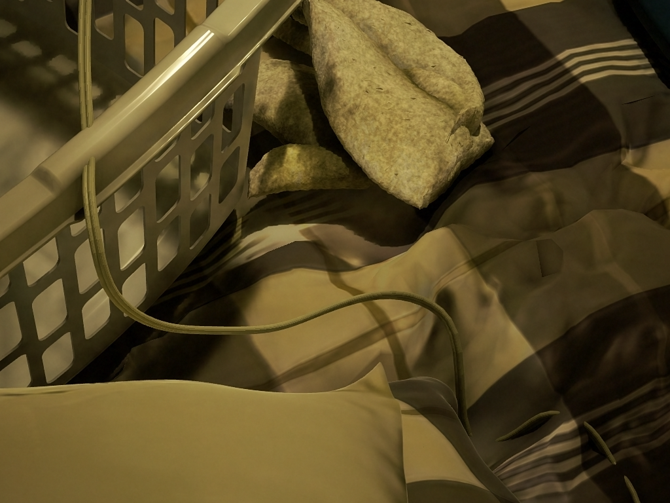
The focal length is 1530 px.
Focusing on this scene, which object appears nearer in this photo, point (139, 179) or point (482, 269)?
point (482, 269)

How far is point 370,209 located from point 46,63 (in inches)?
11.09

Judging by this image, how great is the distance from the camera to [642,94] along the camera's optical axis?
106.2cm

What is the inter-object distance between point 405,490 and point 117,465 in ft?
0.45

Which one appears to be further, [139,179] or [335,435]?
[139,179]

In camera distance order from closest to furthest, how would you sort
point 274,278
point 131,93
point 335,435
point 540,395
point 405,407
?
1. point 335,435
2. point 131,93
3. point 405,407
4. point 540,395
5. point 274,278

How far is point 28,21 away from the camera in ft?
3.81

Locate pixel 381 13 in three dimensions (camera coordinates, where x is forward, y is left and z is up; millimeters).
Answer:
(1071, -33, 166)

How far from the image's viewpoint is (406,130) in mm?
1016

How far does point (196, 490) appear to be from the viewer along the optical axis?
2.104 ft

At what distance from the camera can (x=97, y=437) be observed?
669 mm

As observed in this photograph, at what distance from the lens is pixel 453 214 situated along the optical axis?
100.9cm

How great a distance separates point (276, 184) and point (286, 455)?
1.239 feet

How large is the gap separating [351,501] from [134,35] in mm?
569

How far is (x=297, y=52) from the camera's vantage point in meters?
1.13

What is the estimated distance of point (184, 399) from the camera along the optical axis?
72.7 centimetres

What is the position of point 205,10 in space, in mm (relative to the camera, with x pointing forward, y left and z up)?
(1163, 98, 183)
